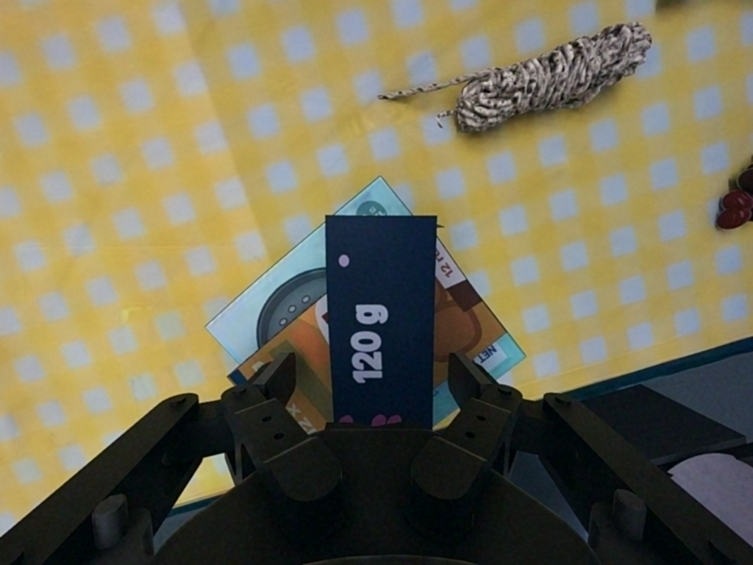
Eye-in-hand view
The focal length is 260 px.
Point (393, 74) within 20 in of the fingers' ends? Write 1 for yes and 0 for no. 1
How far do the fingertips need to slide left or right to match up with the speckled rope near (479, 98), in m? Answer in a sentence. The off-center distance of the speckled rope near (479, 98) from the gripper centerline is 0.092 m right.
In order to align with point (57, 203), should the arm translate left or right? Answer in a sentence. To line up with point (57, 203), the gripper must shift left.
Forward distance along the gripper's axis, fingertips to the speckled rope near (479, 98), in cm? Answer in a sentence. Along where the gripper points, the separation between its tips and the speckled rope near (479, 98) is 8.8 cm.
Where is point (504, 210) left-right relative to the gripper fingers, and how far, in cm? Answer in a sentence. The sideways correction needed to align the end effector with point (504, 210) is 13.8 cm right.
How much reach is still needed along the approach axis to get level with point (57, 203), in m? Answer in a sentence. The approach depth from the fingertips to point (57, 203) is about 0.128 m.
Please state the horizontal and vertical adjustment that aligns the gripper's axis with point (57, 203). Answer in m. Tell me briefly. The gripper should go 0.313 m left and 0.113 m up.
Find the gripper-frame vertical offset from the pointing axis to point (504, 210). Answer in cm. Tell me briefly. It's 10.8 cm up in the gripper's frame.
